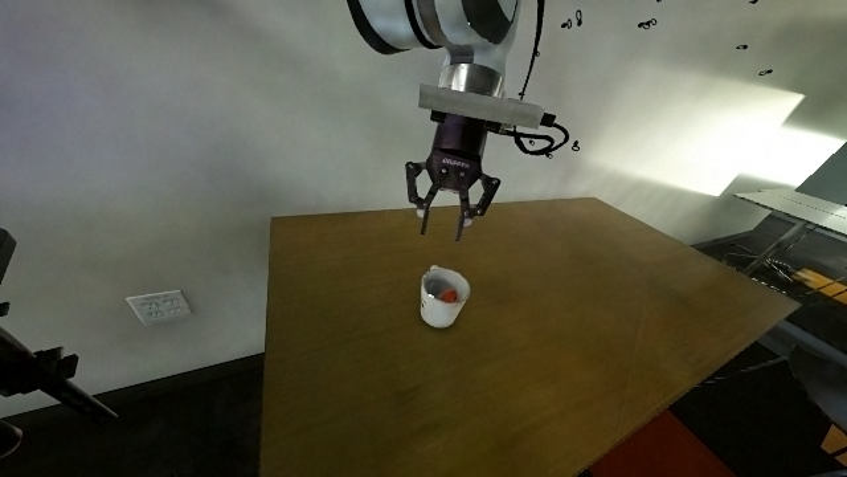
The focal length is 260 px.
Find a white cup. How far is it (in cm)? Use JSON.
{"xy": [438, 284], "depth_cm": 54.8}
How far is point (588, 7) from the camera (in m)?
0.771
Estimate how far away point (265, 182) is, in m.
0.687
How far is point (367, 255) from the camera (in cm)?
67.2
